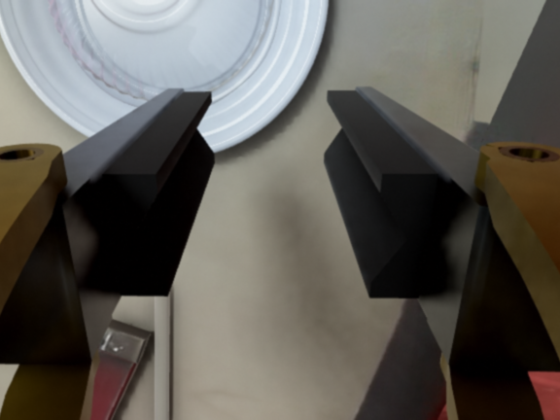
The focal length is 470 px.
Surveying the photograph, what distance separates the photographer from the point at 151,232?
2.92 inches

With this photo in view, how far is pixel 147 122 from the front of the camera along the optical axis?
0.292 feet

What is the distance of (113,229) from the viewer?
6.7 cm

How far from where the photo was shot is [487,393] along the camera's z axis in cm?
5.8

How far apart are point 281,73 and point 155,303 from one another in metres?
0.12

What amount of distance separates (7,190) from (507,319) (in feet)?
0.18

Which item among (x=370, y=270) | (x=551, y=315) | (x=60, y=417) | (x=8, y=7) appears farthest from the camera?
(x=8, y=7)

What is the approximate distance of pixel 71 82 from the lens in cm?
18.8

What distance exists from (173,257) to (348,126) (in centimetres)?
4.2

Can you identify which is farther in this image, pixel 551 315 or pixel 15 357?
pixel 15 357

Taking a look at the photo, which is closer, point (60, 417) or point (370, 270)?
point (60, 417)

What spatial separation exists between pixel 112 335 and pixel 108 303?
0.513 ft

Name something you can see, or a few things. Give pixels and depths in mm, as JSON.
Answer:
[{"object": "glue stick", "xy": [162, 359], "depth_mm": 217}]

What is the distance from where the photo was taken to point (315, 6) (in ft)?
0.60

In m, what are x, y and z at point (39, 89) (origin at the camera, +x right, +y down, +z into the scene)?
(-0.096, -0.048, 0.182)

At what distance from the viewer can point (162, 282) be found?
0.07m

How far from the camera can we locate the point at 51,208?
47 millimetres

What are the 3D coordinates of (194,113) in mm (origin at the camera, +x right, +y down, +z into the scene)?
(-18, -21, 100)
